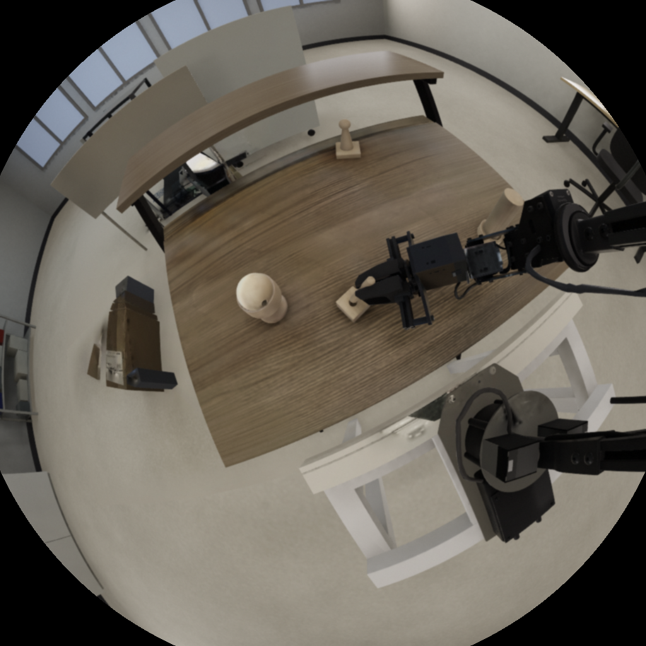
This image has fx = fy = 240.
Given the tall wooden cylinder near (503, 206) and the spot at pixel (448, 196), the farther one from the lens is the spot at pixel (448, 196).
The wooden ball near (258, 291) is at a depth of 9.5 in.
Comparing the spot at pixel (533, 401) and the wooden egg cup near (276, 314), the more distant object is the wooden egg cup near (276, 314).
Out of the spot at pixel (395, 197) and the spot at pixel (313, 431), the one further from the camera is the spot at pixel (395, 197).
